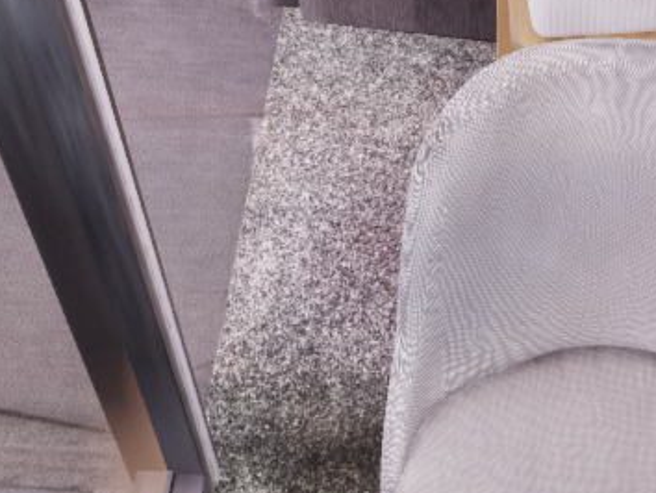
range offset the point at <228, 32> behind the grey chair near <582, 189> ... 1.18 metres
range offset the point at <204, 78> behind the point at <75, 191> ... 1.05 metres
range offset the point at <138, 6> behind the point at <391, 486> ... 1.16 metres
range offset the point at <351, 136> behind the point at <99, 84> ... 1.04 metres
